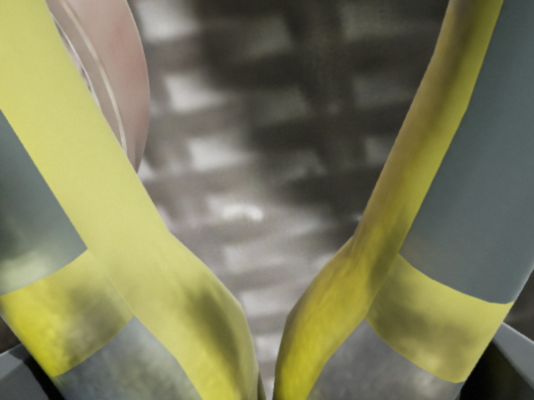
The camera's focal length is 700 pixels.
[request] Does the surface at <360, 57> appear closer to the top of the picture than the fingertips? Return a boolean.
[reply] True.
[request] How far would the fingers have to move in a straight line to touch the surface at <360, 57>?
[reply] The fingertips are 9 centimeters from the surface at <360, 57>.
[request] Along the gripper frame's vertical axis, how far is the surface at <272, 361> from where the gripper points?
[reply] For the arm to point straight at the surface at <272, 361>, its up/down shift in the gripper frame is 8 centimeters down.
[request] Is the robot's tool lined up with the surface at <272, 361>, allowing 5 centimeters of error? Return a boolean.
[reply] False
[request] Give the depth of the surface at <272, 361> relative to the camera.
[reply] 21 centimeters from the camera.
